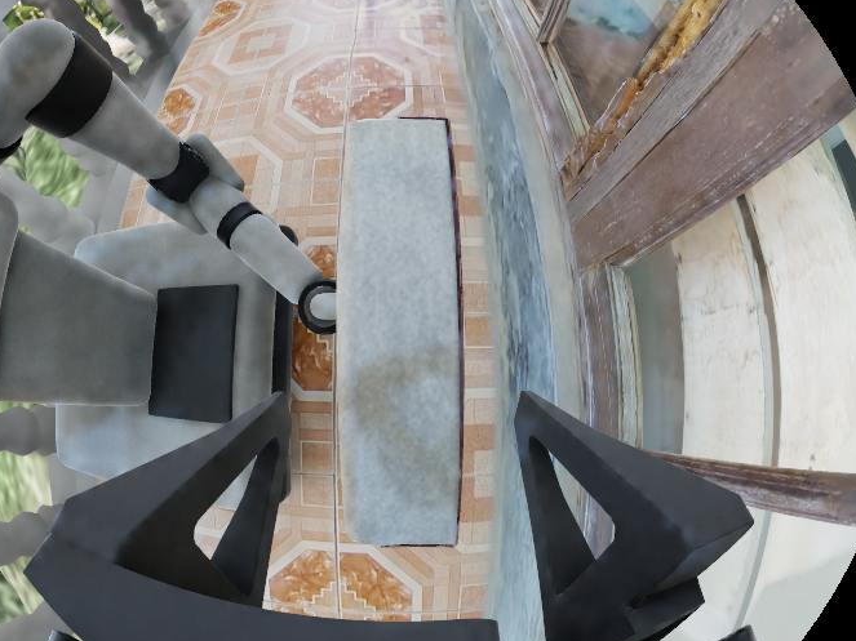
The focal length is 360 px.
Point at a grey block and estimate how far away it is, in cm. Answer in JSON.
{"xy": [385, 455], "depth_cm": 12.7}
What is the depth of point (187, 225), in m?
0.414
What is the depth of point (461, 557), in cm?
57.4
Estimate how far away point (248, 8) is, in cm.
91.8
